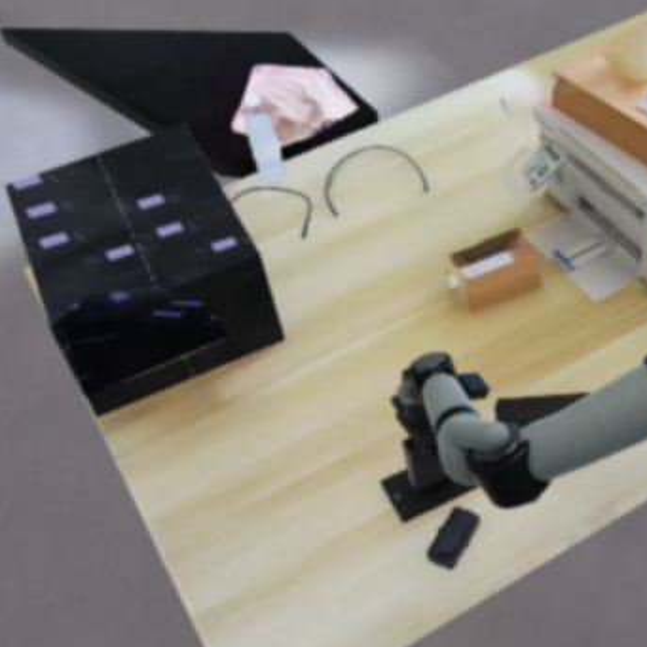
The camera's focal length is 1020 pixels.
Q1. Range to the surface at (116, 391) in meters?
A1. Estimated at 1.93 m.

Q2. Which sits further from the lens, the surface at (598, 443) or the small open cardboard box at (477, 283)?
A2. The farther one is the small open cardboard box at (477, 283).

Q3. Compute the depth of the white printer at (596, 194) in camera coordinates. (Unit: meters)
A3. It's 1.95 m away.

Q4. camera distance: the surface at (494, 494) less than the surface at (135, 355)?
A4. Yes

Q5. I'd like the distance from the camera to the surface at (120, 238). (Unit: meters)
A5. 1.95 m or so.

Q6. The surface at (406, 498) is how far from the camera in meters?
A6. 1.68 m, roughly.

